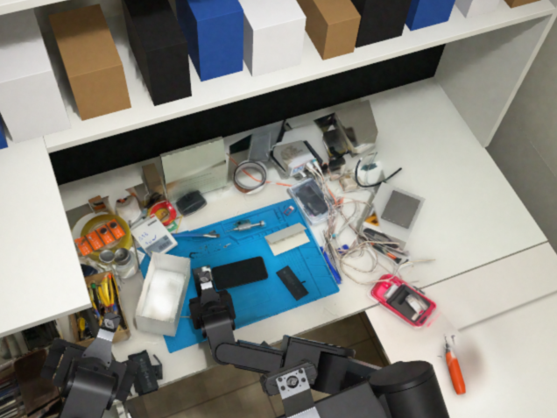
[INFO] real distance the surface at (265, 27) to the brown tool box @ (97, 279) (centimeters): 78
[INFO] depth to the black phone screen @ (248, 265) (centimeters): 175
[INFO] dist the white box @ (163, 311) to the blue silicone repair mat @ (256, 305) (centimeters): 23
[INFO] lens-to-blue silicone repair mat @ (256, 305) distance (centimeters): 170
[INFO] the brown tool box @ (97, 279) camera distance (centimeters): 168
[INFO] camera depth of the white box @ (163, 311) (centimeters): 167
[INFO] the surface at (59, 116)/the large yellow tape roll @ (102, 221) farther from lens: large yellow tape roll @ (102, 221)
[INFO] farther from camera (the surface at (265, 27) vs the surface at (186, 267)): surface at (186, 267)
